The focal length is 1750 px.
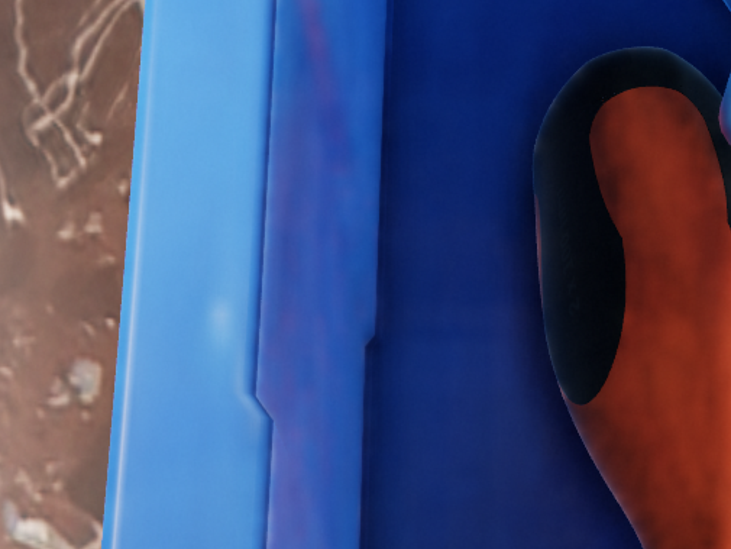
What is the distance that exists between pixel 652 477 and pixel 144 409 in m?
0.090

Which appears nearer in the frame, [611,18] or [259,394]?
[259,394]

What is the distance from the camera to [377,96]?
22.3cm

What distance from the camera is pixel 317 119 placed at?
0.154m

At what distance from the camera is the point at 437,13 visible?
0.790ft

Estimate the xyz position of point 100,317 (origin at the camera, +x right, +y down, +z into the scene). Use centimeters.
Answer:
(-4.2, 0.7, 28.0)

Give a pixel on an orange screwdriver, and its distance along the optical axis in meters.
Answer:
[701, 371], 0.188 meters

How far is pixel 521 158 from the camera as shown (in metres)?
0.233

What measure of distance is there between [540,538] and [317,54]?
0.090 meters

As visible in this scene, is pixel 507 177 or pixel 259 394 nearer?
pixel 259 394

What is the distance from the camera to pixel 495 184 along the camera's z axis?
232mm

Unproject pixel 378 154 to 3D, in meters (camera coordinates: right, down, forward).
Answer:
(0.002, -0.016, 0.228)

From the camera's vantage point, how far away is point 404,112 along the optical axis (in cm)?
23.6

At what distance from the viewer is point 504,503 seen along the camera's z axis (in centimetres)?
21.8

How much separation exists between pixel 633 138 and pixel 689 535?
48mm

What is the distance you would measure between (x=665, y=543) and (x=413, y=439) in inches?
1.75

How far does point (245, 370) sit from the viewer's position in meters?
0.112

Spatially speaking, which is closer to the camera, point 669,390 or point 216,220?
point 216,220
